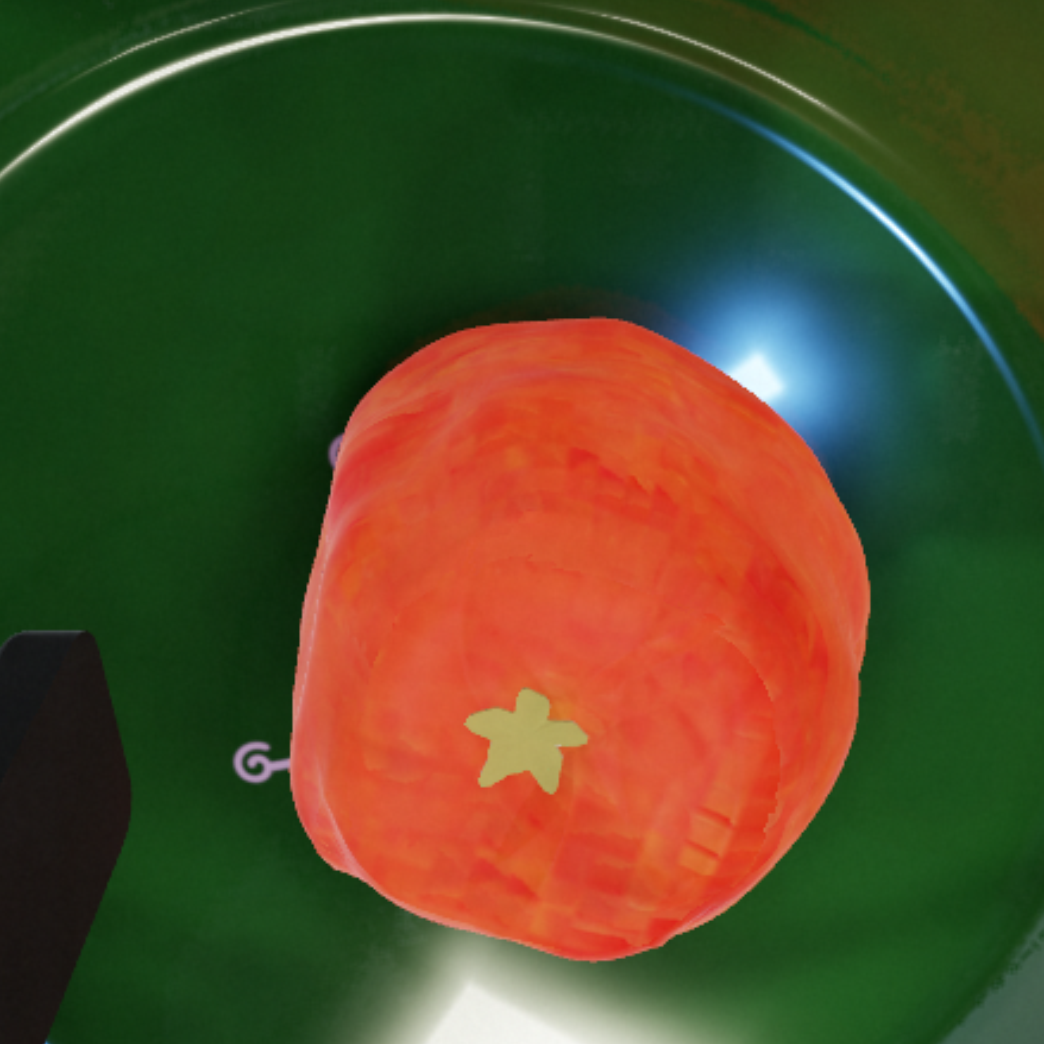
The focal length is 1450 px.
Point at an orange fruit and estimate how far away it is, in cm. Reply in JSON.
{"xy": [598, 664], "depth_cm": 12.8}
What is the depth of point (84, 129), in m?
0.166
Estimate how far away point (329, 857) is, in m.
0.144
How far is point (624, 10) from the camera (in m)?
0.161
